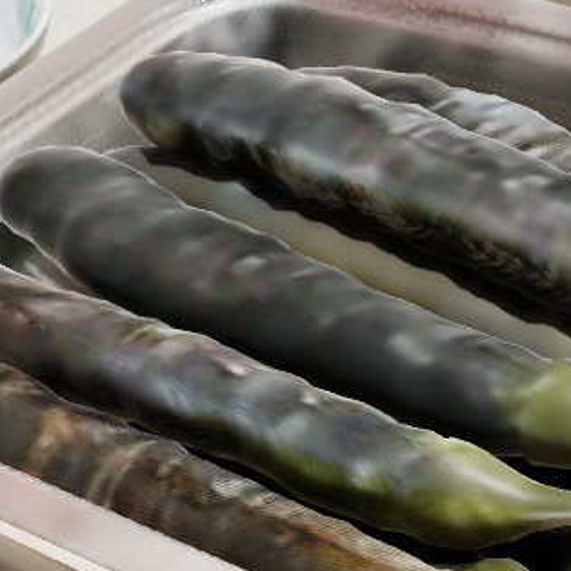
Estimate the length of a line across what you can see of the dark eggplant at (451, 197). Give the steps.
True size ≈ 3.4 cm
Endpoints: (428, 254), (477, 134)
Size in the image = √((477 - 428)² + (254 - 134)²) = 130 px
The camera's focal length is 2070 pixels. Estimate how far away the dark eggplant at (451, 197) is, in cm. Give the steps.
Distance from the camera = focal length · true size / size in the image = 2070 · 3.4 / 130 = 54.1 cm
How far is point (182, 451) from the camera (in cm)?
49.5
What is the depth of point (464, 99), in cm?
58.9
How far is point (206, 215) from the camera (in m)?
0.547
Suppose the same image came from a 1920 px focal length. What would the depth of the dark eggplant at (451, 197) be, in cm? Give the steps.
Distance from the camera = focal length · true size / size in the image = 1920 · 3.4 / 130 = 50.2 cm
